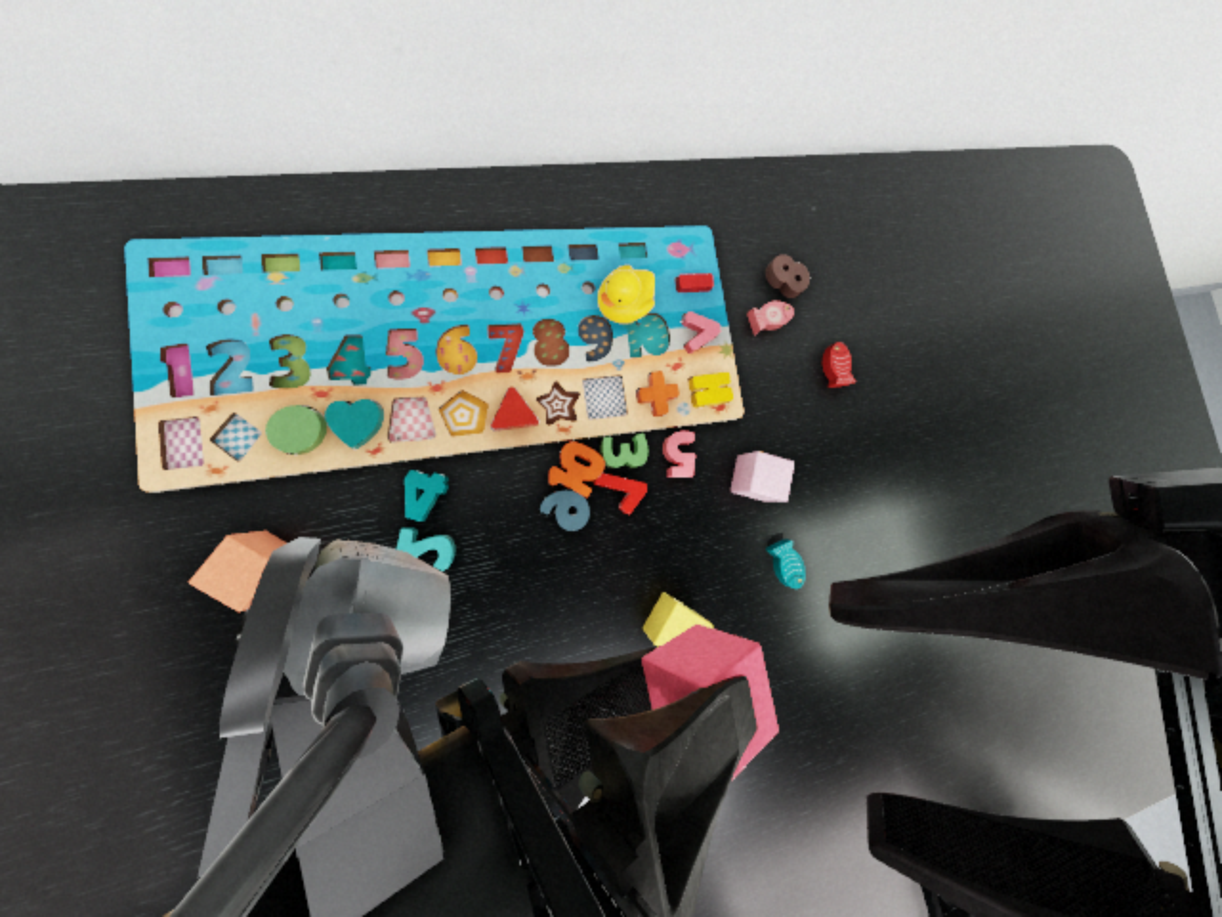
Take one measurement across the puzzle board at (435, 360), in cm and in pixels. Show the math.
True size ≈ 17.9 cm
Endpoints: (428, 233), (441, 456)
Apparent size = √((441 − 428)² + (456 − 233)²) = 223 px
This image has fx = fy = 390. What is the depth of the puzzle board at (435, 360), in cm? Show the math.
Depth = focal length × true size / apparent size = 390 × 17.9 / 223 = 31.3 cm
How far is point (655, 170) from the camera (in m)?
0.36
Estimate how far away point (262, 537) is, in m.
0.26
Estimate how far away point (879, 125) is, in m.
0.40
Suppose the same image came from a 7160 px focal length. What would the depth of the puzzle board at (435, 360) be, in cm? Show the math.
Depth = focal length × true size / apparent size = 7160 × 17.9 / 223 = 574.7 cm
